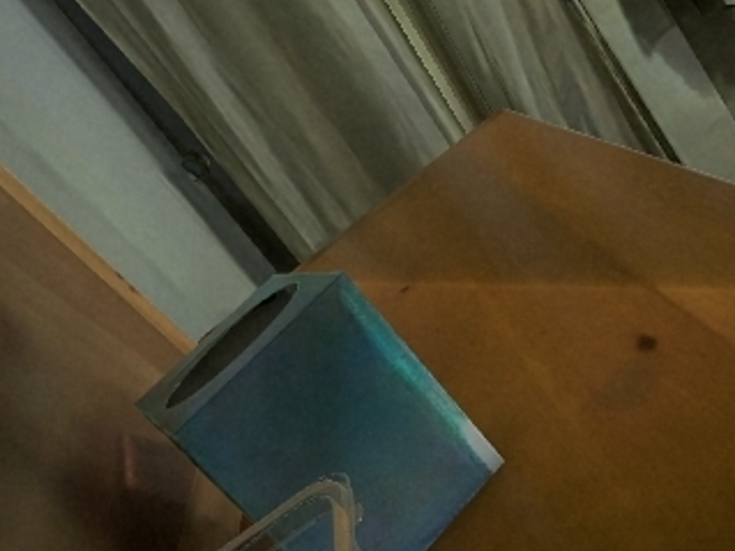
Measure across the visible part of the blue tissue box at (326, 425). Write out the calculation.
Actual size ≈ 15.7 cm
Endpoints: (223, 322), (437, 536)
Size in the image = √((437 - 223)² + (536 - 322)²) = 303 px
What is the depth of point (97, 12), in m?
1.595
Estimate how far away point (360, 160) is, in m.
1.726
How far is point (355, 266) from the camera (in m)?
0.928
